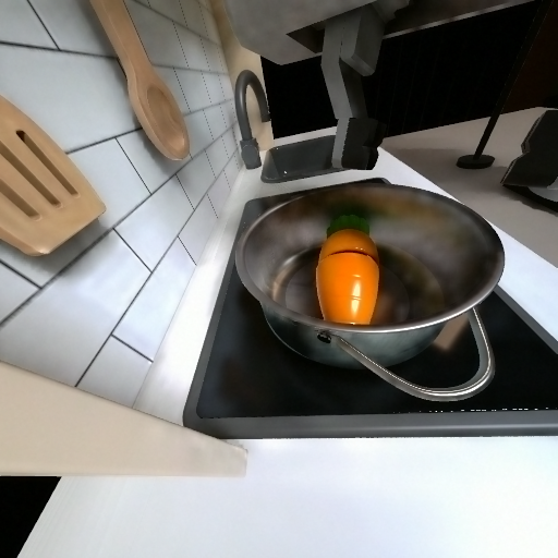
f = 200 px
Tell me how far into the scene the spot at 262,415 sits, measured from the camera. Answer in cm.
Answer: 10
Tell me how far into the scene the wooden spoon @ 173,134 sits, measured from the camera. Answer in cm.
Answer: 16
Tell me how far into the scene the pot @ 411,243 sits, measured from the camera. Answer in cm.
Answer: 14
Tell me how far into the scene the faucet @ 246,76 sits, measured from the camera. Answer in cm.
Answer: 35
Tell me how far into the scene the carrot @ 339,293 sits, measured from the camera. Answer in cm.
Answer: 10
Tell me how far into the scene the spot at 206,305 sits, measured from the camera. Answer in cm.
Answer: 16
